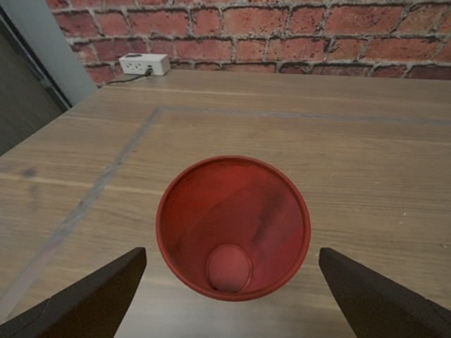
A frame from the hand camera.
Question: Tell me the sideways distance I'd have to cover to line up with the red cup at (199, 231). Use inches.
Answer: Should be 1.0in to the left.

Question: Using the camera on the wrist, should the hand be nudged up or down to point right at the spot at (201, 155)?
Answer: Go up to aim at the spot at (201, 155).

Question: Depth to the red cup at (199, 231), please. Use inches.
Answer: It's 5.8in away.

Question: What left-right shift would put the TCP in line with the spot at (377, 214)? Use inches.
Answer: 8.0in to the right.

Question: Estimate depth: the spot at (15, 237). Use inches.
Answer: About 8.2in from the camera.

